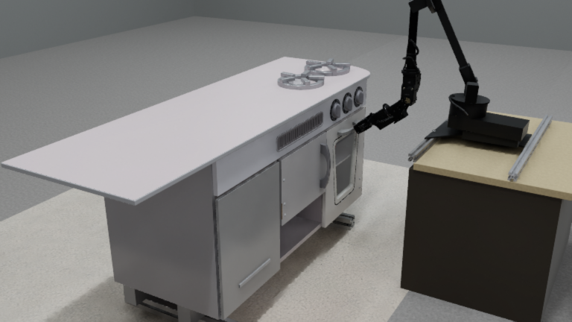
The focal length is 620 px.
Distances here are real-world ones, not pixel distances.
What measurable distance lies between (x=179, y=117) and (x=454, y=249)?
2.458 ft

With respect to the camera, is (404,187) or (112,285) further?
(404,187)

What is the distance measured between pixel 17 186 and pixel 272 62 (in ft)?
3.55

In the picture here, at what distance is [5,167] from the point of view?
3.947 feet

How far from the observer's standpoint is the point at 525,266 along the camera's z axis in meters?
1.48

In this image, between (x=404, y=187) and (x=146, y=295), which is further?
(x=404, y=187)

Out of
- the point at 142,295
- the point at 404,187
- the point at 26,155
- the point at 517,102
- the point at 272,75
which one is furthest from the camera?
the point at 517,102

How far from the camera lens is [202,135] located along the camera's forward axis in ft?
4.43

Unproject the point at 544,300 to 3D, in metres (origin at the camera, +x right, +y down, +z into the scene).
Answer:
(0.619, 0.332, 1.494)

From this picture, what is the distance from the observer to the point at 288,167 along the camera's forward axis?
4.988ft

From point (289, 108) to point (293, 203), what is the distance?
0.786 ft

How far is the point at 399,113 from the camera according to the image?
1.67 m

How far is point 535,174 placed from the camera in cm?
146.4

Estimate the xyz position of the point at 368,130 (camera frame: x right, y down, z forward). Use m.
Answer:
(0.380, -0.139, 2.881)

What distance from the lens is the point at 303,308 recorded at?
5.221ft

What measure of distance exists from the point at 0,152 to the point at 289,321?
1697 mm

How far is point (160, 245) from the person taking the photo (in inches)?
55.36

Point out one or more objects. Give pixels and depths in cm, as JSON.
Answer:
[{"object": "cabinet door", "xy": [259, 206], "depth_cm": 143.1}]
